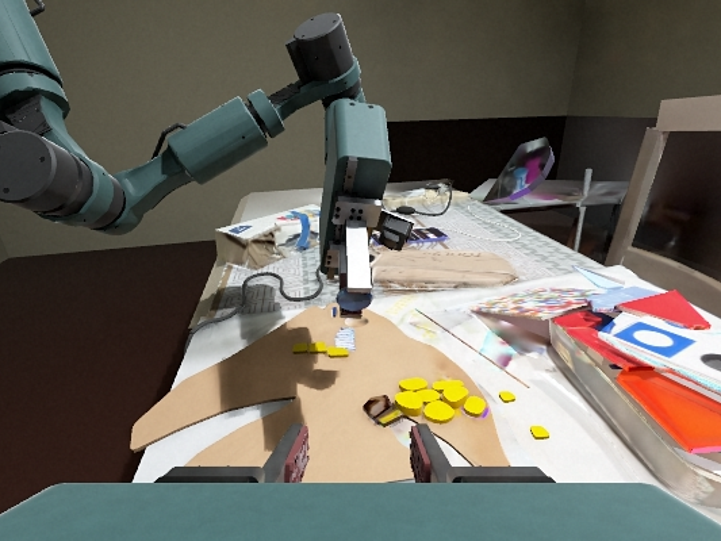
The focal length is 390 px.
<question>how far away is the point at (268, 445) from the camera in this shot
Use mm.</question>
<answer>The depth is 348 millimetres.</answer>
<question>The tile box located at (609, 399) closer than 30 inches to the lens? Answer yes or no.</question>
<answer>yes</answer>
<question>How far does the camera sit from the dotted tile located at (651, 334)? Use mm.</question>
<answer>It's 370 millimetres away.</answer>
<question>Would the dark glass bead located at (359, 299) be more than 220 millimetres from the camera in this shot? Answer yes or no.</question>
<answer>yes</answer>
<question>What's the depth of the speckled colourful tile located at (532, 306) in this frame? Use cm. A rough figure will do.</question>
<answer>Approximately 50 centimetres.</answer>
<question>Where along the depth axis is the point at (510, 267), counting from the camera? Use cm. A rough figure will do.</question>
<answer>Its depth is about 68 centimetres.</answer>
